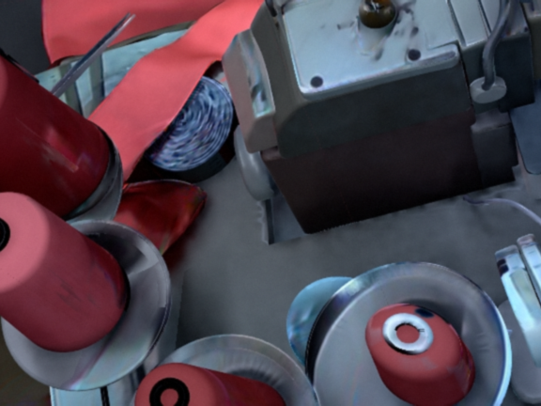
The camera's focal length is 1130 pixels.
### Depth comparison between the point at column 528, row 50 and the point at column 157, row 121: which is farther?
the point at column 157, row 121

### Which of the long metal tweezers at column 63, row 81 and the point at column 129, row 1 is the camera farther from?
the point at column 129, row 1

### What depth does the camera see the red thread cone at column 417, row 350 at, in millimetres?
662 mm

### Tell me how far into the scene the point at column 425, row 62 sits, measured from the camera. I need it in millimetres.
789 mm

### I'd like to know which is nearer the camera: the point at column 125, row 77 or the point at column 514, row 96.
the point at column 514, row 96

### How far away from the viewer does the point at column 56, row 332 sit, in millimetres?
756 mm

